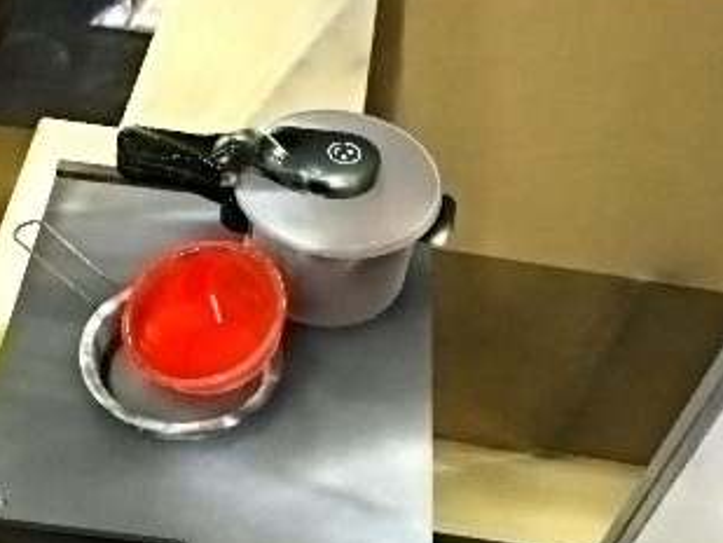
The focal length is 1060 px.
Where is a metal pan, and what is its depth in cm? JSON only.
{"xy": [125, 392], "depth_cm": 69.4}
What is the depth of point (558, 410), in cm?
128.3
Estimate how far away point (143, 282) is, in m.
0.688
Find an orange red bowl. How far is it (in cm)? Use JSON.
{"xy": [214, 303], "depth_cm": 71.6}
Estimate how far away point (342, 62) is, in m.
1.120
